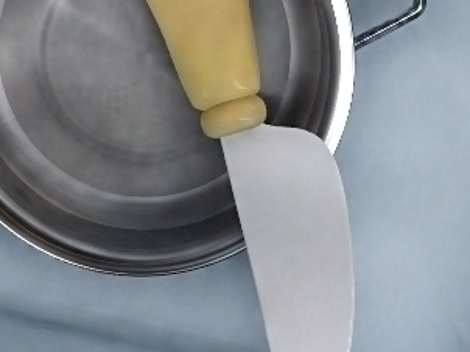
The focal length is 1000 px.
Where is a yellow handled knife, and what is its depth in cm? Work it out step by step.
Position in the image: (293, 256)
Endpoints: (230, 180), (328, 147)
Span in the image = sqrt((328 - 230)^2 + (180 - 147)^2) = 103 px
Physical span: about 2.5 cm
Depth = focal length * physical span / span in the image = 1000 * 2.5 / 103 = 24.3 cm
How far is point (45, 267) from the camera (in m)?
0.282
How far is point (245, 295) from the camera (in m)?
0.283
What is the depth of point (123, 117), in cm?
26.6
